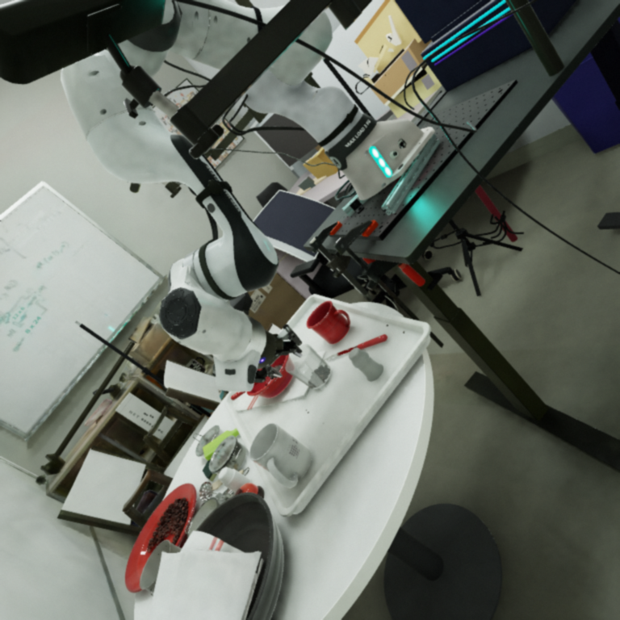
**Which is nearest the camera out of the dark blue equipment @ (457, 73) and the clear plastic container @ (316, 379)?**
The clear plastic container

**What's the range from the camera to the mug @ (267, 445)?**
85.7 cm

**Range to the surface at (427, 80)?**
201.0 cm

